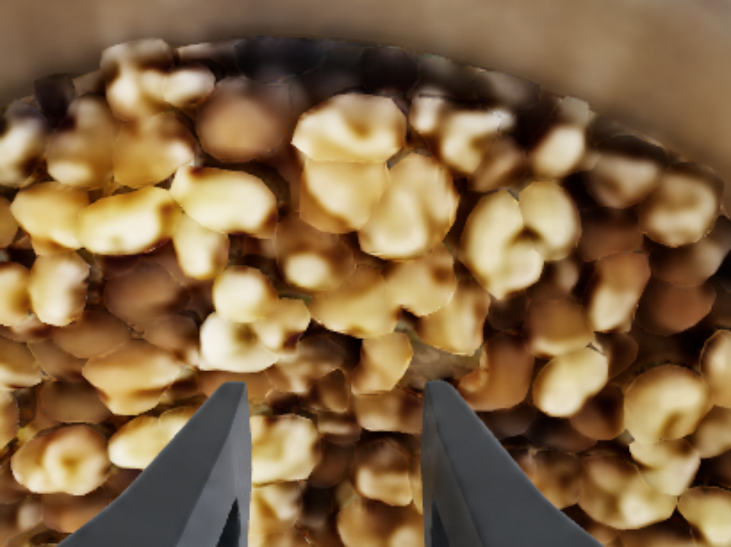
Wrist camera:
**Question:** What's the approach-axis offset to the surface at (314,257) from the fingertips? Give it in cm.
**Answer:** Approx. 4.5 cm.

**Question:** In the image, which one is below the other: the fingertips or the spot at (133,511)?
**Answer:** The spot at (133,511).

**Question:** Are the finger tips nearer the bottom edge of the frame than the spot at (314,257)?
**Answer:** Yes.

